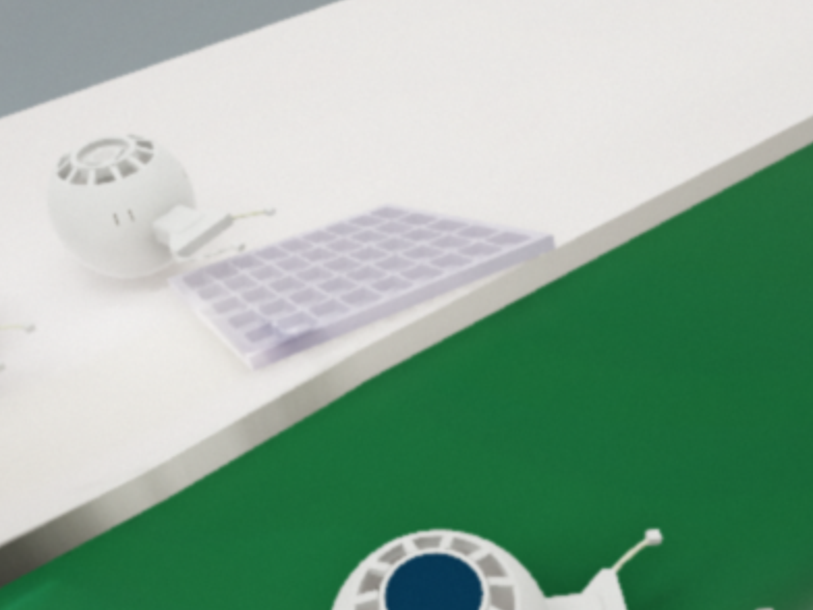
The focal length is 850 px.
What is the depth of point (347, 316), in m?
0.35
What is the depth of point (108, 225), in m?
0.36
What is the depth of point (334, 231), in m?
0.40
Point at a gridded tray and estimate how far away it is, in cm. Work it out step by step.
Pixel: (283, 285)
Edges: (207, 326), (502, 224)
Apparent size = √((502 − 207)² + (326 − 224)²) = 312 px
True size ≈ 13.9 cm
Distance from the camera = focal length × true size / apparent size = 850 × 13.9 / 312 = 37.9 cm
